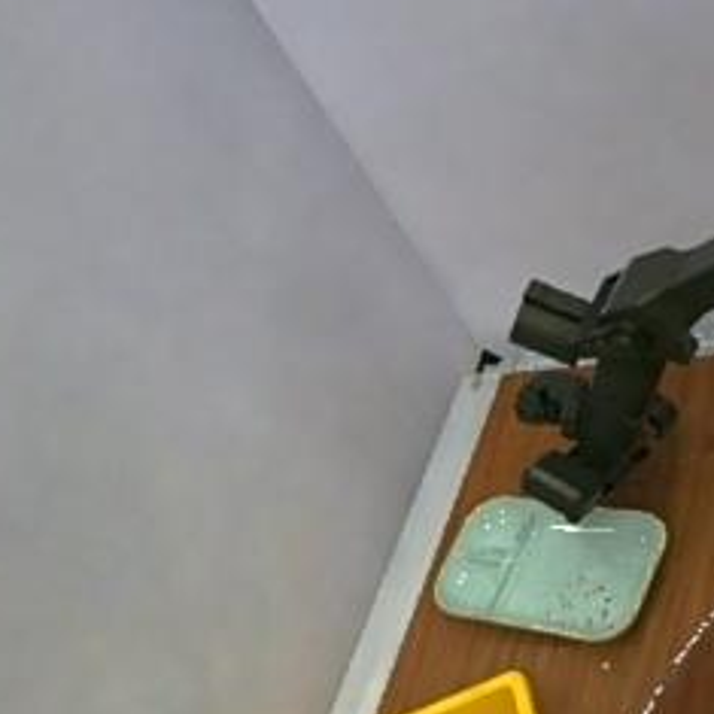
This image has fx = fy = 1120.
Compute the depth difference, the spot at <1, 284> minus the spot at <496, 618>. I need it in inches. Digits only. -6.8
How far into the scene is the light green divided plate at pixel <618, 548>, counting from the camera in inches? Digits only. 39.4
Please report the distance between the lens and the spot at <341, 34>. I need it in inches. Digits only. 42.2
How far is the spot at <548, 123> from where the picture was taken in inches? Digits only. 41.8
